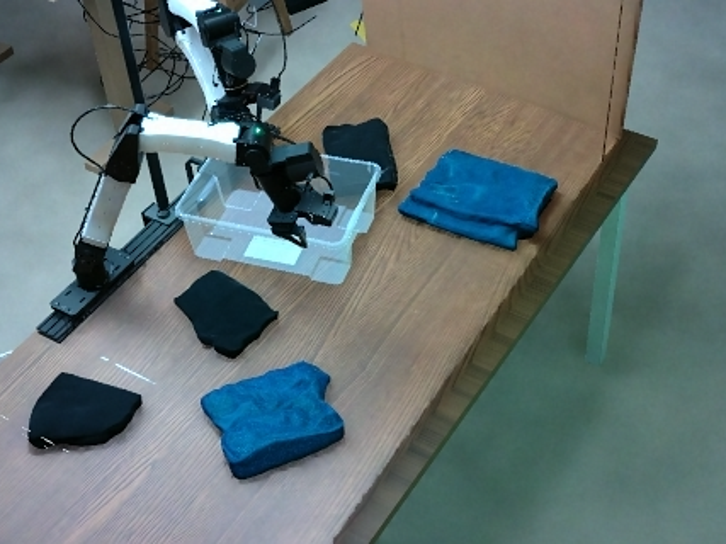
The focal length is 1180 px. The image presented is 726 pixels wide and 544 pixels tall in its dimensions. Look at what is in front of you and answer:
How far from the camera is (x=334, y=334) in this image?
2.42 metres

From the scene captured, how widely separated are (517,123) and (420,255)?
0.52 meters

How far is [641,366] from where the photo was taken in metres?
3.30

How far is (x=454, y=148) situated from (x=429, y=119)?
0.429 ft

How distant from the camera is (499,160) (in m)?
2.79

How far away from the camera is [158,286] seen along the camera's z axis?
8.348 feet

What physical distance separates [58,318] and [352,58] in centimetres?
111.1

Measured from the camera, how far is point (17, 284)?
3.67 metres

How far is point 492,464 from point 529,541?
24.7 centimetres

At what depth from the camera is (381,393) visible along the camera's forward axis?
2298mm

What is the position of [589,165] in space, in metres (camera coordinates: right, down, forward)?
(0.531, -0.250, 2.756)

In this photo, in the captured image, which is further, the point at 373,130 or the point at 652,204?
the point at 652,204

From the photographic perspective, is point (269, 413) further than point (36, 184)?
No

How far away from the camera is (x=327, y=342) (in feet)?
7.88

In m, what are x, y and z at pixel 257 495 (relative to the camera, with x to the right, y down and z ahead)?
(-0.191, 0.406, 2.144)

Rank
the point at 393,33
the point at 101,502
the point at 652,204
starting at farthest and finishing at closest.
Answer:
the point at 652,204 > the point at 393,33 > the point at 101,502

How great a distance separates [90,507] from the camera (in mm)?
2146
